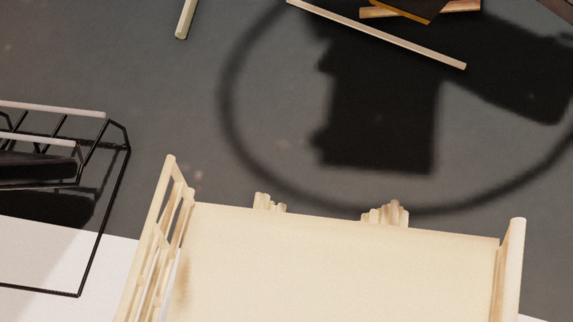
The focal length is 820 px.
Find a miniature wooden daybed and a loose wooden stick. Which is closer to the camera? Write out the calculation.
Miniature wooden daybed: pixel (476, 273), depth ≈ 35.0 cm
Loose wooden stick: pixel (185, 15), depth ≈ 51.6 cm
Comparison: 35.0 < 51.6
Answer: miniature wooden daybed
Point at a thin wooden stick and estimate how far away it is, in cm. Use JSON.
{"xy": [408, 45], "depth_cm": 48.9}
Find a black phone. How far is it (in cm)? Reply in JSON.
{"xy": [13, 171], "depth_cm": 35.2}
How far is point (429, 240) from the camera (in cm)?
35.9
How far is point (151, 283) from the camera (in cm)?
33.4
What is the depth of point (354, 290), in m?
0.349
